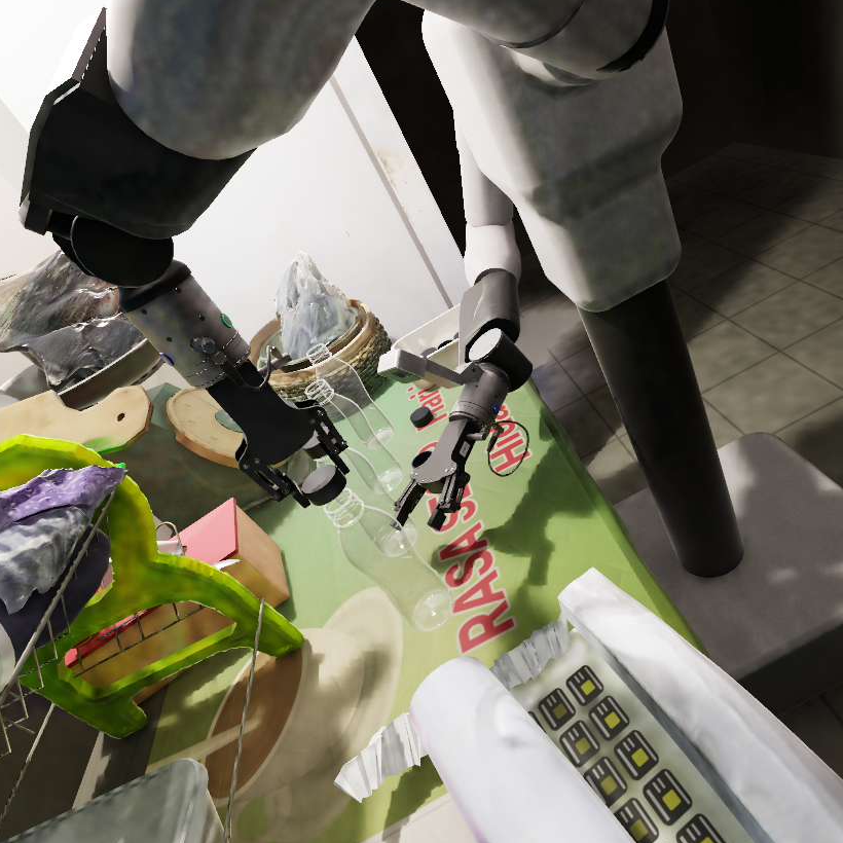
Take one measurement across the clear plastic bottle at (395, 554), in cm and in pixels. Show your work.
True size ~ 5.9 cm
Endpoints: (366, 578), (411, 542)
Size in the image = sqrt((411 - 366)**2 + (578 - 542)**2) = 58 px
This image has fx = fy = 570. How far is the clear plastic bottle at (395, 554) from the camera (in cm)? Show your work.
Depth = focal length * true size / size in the image = 570 * 5.9 / 58 = 58.0 cm
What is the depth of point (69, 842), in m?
0.47
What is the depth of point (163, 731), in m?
0.74
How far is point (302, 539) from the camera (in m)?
0.93
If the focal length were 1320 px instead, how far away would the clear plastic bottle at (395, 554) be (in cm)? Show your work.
Depth = focal length * true size / size in the image = 1320 * 5.9 / 58 = 134.3 cm
